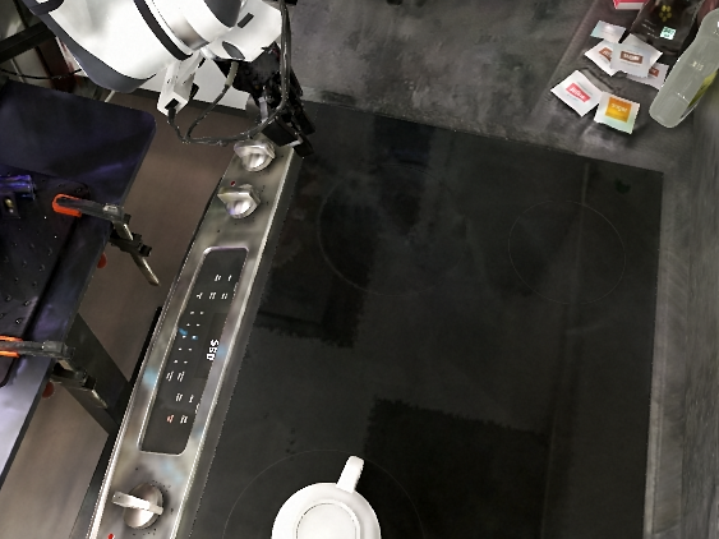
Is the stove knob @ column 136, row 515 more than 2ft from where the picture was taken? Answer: Yes
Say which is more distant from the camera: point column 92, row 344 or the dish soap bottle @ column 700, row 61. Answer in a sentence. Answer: Comparing the dish soap bottle @ column 700, row 61 and point column 92, row 344, the more distant object is point column 92, row 344.
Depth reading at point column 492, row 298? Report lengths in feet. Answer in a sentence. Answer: The camera sees point column 492, row 298 at a depth of 3.4ft.
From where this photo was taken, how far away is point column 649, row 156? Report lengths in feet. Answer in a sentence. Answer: Point column 649, row 156 lies at roughly 3.8ft from the camera.
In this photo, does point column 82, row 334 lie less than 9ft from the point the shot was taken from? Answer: Yes
